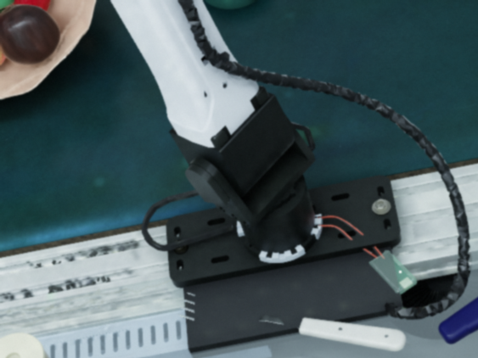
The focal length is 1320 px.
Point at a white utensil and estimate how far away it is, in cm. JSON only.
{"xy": [350, 333], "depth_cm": 106.6}
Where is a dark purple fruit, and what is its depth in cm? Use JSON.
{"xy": [29, 35], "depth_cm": 126.6}
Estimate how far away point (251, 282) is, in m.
1.11
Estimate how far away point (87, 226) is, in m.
1.19
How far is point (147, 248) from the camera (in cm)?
117.0
